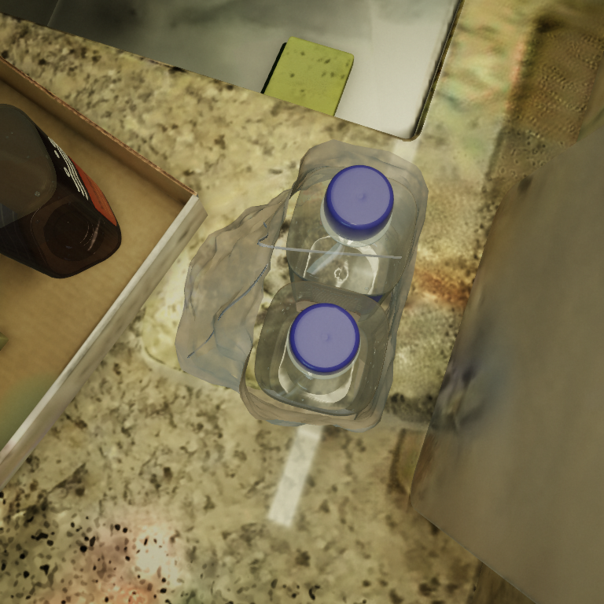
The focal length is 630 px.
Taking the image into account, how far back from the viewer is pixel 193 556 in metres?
0.417

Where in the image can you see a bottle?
(318, 346)

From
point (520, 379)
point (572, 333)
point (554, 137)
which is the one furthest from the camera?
point (554, 137)

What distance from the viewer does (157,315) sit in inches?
17.37

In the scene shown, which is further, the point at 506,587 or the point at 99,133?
the point at 99,133

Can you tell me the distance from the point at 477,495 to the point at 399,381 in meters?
0.127

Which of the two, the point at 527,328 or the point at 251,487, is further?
the point at 251,487

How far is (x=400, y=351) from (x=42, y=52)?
34.6 cm

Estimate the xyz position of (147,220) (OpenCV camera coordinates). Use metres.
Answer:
(-0.110, -0.058, 0.448)

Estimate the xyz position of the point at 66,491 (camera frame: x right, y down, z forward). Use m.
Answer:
(-0.159, 0.127, 0.424)

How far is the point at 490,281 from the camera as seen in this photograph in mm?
406

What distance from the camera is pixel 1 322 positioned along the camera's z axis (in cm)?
43.9

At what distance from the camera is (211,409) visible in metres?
0.431

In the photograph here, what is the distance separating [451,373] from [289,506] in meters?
0.140

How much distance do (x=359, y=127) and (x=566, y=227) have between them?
18.9cm

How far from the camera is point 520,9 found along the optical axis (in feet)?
1.551

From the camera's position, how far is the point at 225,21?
2.056 feet

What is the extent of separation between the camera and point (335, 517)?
16.52 inches
